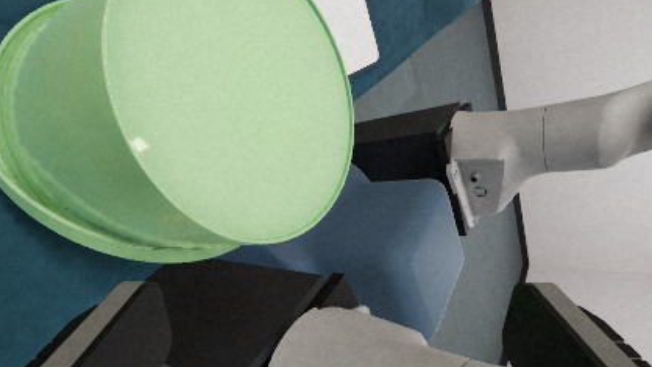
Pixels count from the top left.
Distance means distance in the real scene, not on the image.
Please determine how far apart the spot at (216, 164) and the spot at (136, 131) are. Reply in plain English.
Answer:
roughly 2.7 cm
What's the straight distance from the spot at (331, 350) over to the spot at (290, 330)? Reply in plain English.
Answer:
Somewhere around 4.3 cm.
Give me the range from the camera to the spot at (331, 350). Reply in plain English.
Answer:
26.4 cm from the camera.
